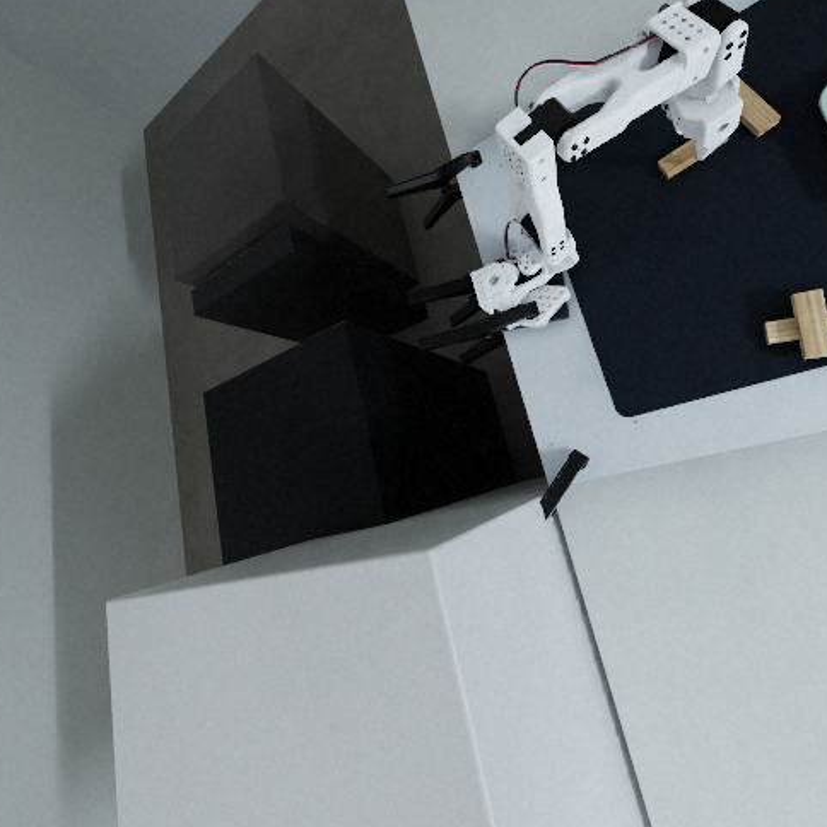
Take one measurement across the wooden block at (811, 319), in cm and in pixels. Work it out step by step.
Physical span ≈ 6.4 cm
Opposite edges: (806, 292), (819, 356)
Span in pixels = √((819 − 806)² + (356 − 292)²) = 65 px
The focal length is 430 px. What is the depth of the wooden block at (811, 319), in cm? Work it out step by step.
Distance from the camera = focal length × physical span / span in pixels = 430 × 6.4 / 65 = 42.3 cm
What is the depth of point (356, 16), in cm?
184.0
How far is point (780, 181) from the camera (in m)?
0.45
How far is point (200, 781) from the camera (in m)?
0.38
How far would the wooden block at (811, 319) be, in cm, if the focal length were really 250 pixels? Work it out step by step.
Distance from the camera = focal length × physical span / span in pixels = 250 × 6.4 / 65 = 24.6 cm
